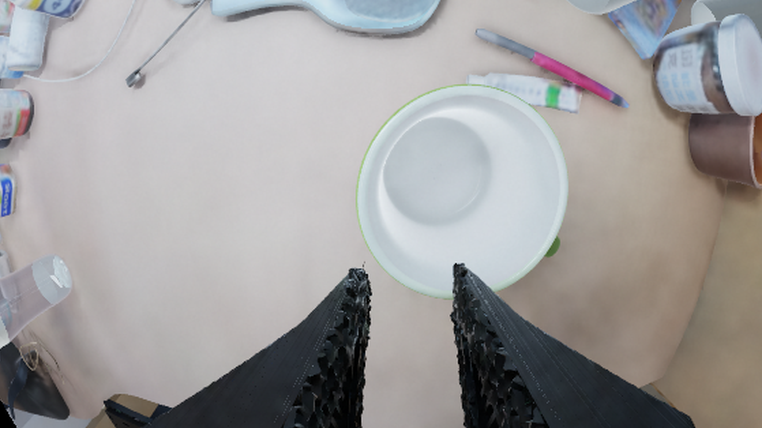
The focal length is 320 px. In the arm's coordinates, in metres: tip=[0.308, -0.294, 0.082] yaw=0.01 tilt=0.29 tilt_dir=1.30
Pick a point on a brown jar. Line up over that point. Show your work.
Brown jar: pixel (683, 79)
Going straight down, the gripper lands at: (392, 195)
Offset right in the image ≈ 0.248 m
Offset up in the image ≈ 0.092 m
Image right, in the arm's axes = (cos(yaw), sin(yaw)) = (cos(0.01), sin(0.01)) = (1.000, 0.010)
Image up, in the arm's axes = (-sin(yaw), cos(yaw)) = (-0.010, 1.000)
Move = offset right * image right + offset up * image up = 0.248 * (1.000, 0.010) + 0.092 * (-0.010, 1.000) = (0.247, 0.094) m
New position = tip + move = (0.308, -0.294) + (0.247, 0.094) = (0.555, -0.200) m
Length of the move = sqrt(0.247^2 + 0.094^2) = 0.264 m
Lined up already (within 0.02 m)? 0.264 >= 0.02, so no
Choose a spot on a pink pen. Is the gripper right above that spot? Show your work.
Pink pen: pixel (558, 68)
Going straight down, the gripper lands at: (392, 195)
Offset right in the image ≈ 0.127 m
Offset up in the image ≈ 0.090 m
Image right, in the arm's axes = (cos(yaw), sin(yaw)) = (cos(0.01), sin(0.01)) = (1.000, 0.010)
Image up, in the arm's axes = (-sin(yaw), cos(yaw)) = (-0.010, 1.000)
Move = offset right * image right + offset up * image up = 0.127 * (1.000, 0.010) + 0.090 * (-0.010, 1.000) = (0.126, 0.091) m
New position = tip + move = (0.308, -0.294) + (0.126, 0.091) = (0.434, -0.203) m
Length of the move = sqrt(0.126^2 + 0.091^2) = 0.155 m
Lined up (within 0.02 m)? 0.155 >= 0.02, so no
